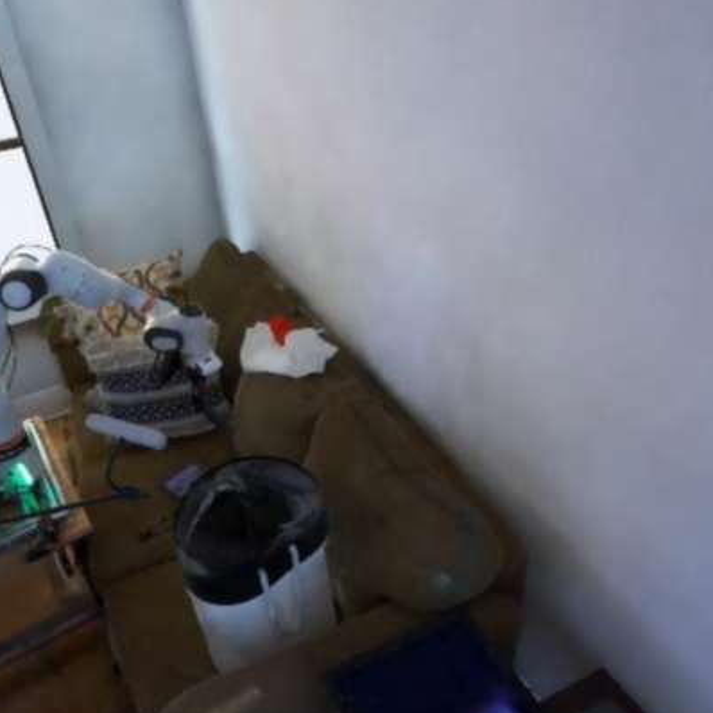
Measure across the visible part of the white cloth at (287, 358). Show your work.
Physical size ~ 14.7 cm
Opposite edges: (286, 374), (291, 331)
Size in pixels = sqrt((291 - 286)**2 + (374 - 331)**2) = 43 px
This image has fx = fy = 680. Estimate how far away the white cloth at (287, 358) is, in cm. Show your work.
Distance = focal length * physical size / size in pixels = 680 * 14.7 / 43 = 232.5 cm
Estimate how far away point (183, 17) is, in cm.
281.9
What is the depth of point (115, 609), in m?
1.98
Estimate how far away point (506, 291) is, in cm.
144.4
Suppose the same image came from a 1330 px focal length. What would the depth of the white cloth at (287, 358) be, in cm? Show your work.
Distance = focal length * physical size / size in pixels = 1330 * 14.7 / 43 = 454.7 cm
